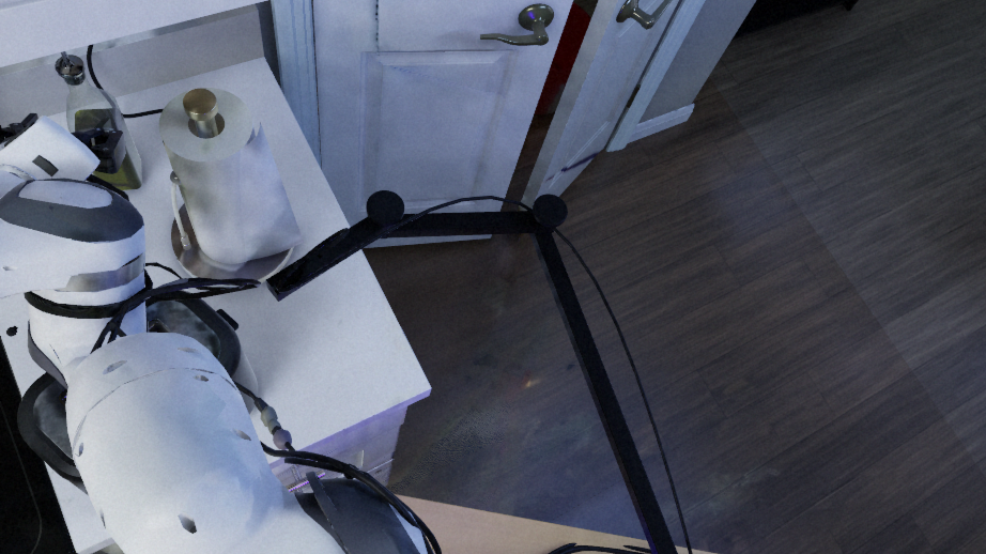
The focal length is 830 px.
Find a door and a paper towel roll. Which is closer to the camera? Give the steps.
Door: pixel (628, 16), depth ≈ 153.9 cm
Paper towel roll: pixel (214, 190), depth ≈ 100.1 cm
Depths: 100.1 < 153.9
Answer: paper towel roll
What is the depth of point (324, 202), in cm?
127.8
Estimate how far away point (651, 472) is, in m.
2.166
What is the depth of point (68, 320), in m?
0.722
